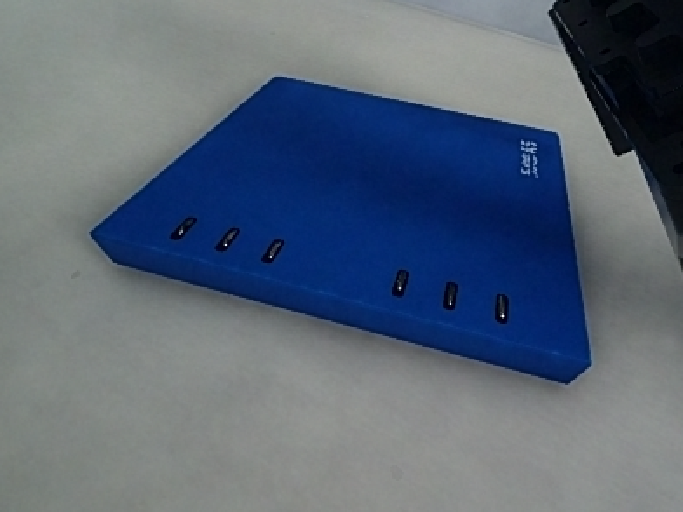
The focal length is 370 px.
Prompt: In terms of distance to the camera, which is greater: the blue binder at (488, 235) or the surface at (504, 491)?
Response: The blue binder at (488, 235)

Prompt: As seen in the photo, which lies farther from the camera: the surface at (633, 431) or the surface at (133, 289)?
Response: The surface at (133, 289)

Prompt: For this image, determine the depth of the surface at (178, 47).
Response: 301 mm

